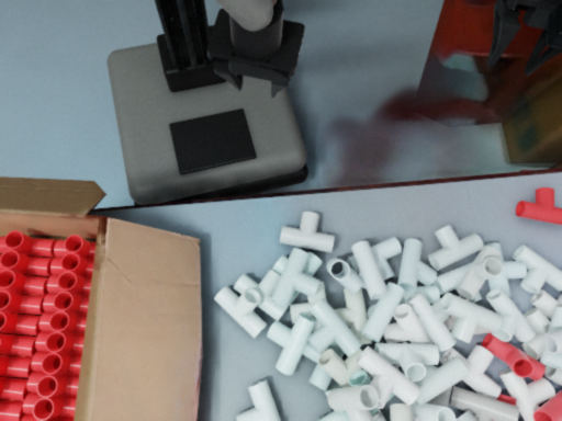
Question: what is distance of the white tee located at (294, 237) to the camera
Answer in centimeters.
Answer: Looking through the camera, the white tee located at (294, 237) is about 56.9cm away.

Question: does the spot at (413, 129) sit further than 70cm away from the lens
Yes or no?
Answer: Yes

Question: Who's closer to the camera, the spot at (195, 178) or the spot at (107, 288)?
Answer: From the camera's viewpoint, the closer of the spot at (195, 178) and the spot at (107, 288) is the spot at (107, 288).

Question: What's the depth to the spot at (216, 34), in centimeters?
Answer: The photo places the spot at (216, 34) at a depth of 48.1cm.

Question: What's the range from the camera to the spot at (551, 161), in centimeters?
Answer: Seen from the camera, the spot at (551, 161) lies at a depth of 133.7cm.

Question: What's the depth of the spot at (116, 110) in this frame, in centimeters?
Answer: The range from the camera to the spot at (116, 110) is 113.3cm.

